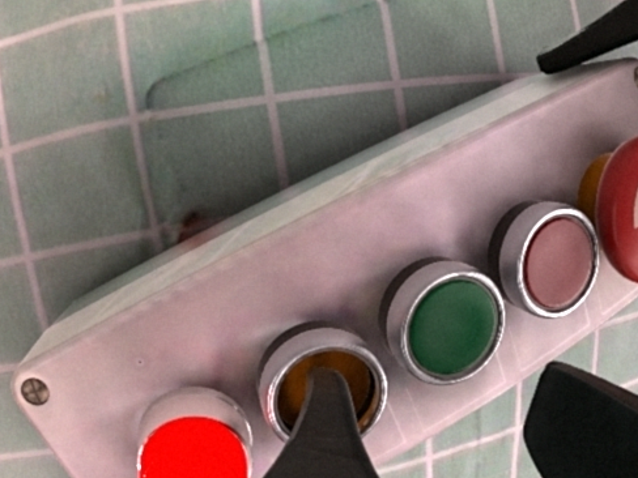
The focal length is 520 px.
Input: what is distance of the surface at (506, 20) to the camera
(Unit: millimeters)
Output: About 181 mm
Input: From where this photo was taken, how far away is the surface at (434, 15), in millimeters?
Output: About 174 mm
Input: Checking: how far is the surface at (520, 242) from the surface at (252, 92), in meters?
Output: About 0.098 m
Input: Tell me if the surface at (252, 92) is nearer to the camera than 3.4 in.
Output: No
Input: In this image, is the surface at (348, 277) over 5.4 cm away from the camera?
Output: Yes
